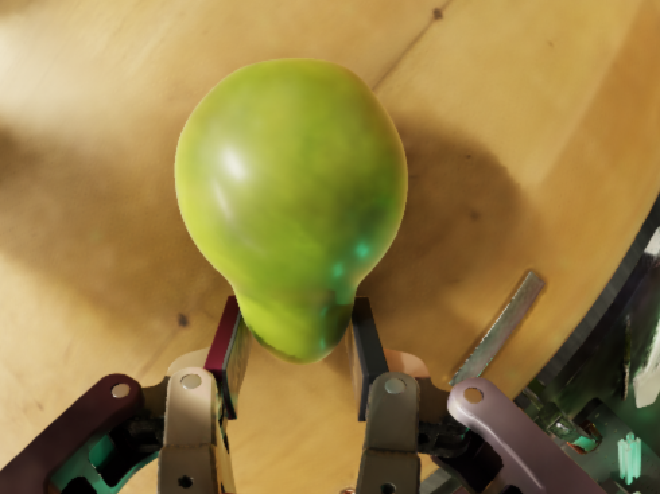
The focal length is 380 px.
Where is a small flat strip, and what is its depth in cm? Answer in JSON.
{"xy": [477, 366], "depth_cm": 13.9}
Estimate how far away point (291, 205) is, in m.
0.075
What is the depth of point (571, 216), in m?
0.137
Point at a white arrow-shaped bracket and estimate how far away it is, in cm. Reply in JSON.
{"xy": [651, 370], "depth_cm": 23.7}
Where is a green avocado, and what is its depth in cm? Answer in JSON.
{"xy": [259, 198], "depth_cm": 7.5}
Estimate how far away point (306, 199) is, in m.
0.075
